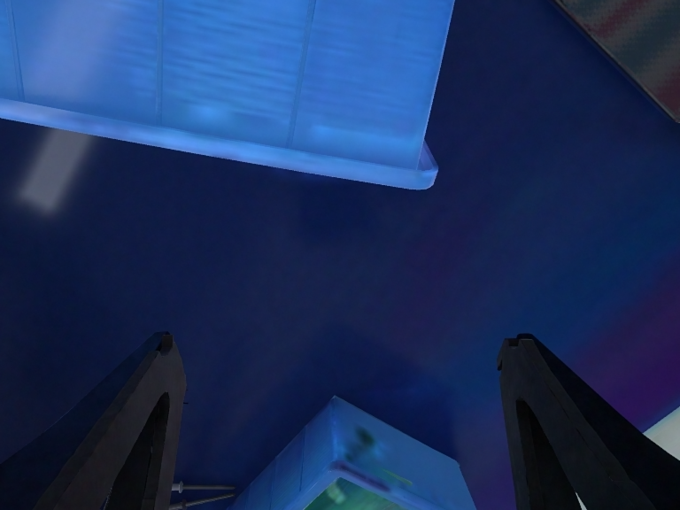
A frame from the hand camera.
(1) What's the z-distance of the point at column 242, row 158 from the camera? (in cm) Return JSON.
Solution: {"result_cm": 10.9}
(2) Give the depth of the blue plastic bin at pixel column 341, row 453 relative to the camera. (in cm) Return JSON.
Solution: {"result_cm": 22.9}
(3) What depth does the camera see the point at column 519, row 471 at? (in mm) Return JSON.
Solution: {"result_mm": 106}
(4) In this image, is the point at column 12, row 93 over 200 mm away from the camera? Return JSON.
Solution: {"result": false}
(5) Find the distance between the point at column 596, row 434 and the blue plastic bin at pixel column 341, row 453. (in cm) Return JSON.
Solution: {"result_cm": 16.6}
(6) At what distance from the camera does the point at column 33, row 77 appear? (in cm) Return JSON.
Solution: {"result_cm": 10.4}
